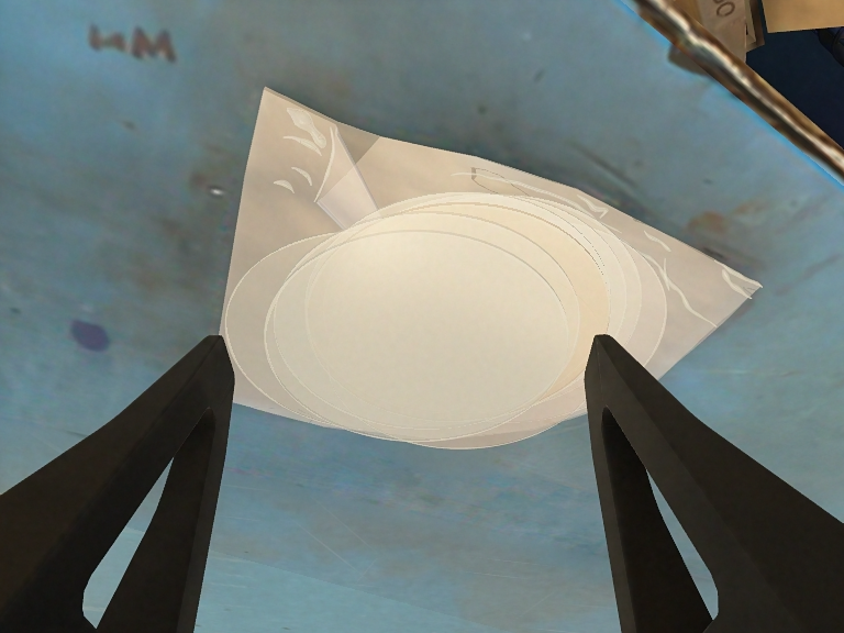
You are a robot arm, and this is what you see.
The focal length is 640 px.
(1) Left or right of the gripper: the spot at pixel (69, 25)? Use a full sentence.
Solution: The lateral correction needed for the spot at pixel (69, 25) is to the left.
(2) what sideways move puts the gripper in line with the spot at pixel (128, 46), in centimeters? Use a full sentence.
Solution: Compared with the fingertips, the spot at pixel (128, 46) sits off to the side by 4.8 cm left.
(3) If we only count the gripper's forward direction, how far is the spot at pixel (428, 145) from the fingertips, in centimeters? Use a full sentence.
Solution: Along where the gripper points, the separation between its tips and the spot at pixel (428, 145) is 1.9 cm.
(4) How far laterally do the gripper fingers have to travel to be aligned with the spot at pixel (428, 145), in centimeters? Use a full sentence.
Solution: Relative to the jaws, the side-to-side position of the spot at pixel (428, 145) is 0.4 cm right.
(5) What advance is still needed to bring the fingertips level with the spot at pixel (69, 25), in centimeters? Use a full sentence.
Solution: For the fingertips to be even with the spot at pixel (69, 25), the arm must advance 1.9 cm.
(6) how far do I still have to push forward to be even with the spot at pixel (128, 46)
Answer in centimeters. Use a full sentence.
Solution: The approach-axis offset between the TCP and the spot at pixel (128, 46) is 1.9 cm.
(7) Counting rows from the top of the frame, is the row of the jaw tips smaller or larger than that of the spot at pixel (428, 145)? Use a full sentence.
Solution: The row number is larger for the jaw tips.
